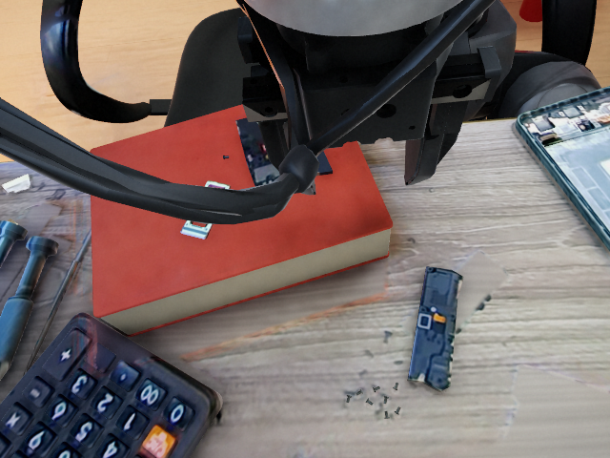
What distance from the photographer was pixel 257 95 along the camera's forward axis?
0.450 ft

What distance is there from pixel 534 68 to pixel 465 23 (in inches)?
14.94

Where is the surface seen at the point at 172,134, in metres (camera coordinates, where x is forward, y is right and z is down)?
(0.279, -0.084, -0.060)

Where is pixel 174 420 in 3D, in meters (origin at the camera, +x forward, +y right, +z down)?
(0.218, -0.064, 0.094)

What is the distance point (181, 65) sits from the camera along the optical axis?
77.3 cm

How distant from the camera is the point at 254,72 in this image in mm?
156

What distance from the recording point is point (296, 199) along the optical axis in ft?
0.801

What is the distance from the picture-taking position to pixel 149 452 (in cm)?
21.4

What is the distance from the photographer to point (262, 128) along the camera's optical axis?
0.165m

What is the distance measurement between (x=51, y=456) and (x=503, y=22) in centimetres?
42.4

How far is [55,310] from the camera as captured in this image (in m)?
0.268

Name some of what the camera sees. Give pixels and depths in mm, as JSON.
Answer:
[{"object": "dark phone module", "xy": [439, 298], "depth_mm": 243}, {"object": "blue screwdriver", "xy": [10, 338], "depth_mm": 252}, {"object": "silver sim tray", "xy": [199, 232], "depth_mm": 239}, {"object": "small white scrap", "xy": [22, 180], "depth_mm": 324}]

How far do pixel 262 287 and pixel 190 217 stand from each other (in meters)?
0.170

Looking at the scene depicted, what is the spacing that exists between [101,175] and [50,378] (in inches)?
8.21

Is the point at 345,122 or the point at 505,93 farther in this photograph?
the point at 505,93

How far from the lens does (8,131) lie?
0.075m

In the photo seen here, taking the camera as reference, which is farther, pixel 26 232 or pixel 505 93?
pixel 505 93
